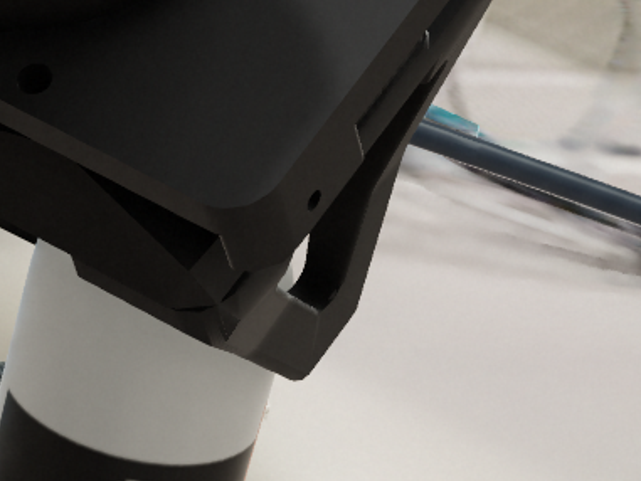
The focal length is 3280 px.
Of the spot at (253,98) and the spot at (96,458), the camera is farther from the spot at (96,458).
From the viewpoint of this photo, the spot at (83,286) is 17 inches away.
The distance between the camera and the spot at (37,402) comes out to 17 inches.
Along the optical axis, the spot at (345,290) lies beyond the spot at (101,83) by 3 inches.
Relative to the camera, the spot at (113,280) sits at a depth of 15 inches.
